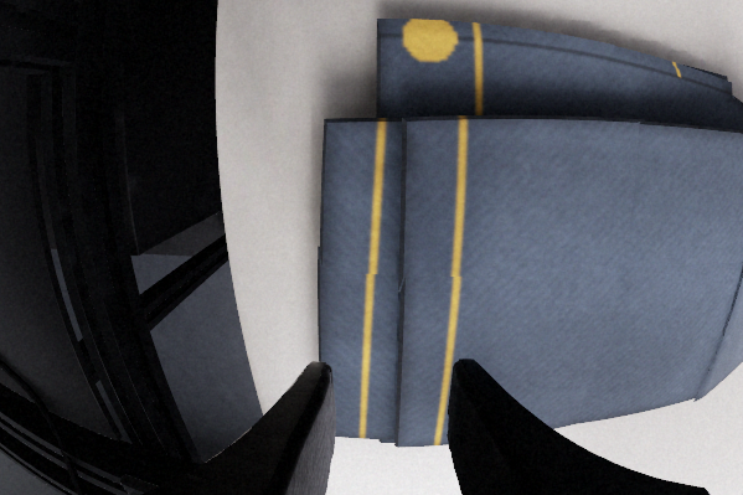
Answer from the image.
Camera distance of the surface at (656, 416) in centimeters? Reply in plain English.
Its depth is about 13.8 cm.
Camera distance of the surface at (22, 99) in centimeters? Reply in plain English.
Its depth is about 10.4 cm.
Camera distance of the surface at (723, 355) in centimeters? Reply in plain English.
Its depth is about 9.9 cm.
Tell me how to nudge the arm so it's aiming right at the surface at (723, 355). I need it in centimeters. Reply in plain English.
The move is 16.0 cm to the right and 2.6 cm down.
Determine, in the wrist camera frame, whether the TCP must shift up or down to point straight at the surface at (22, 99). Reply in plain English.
In the picture, up.
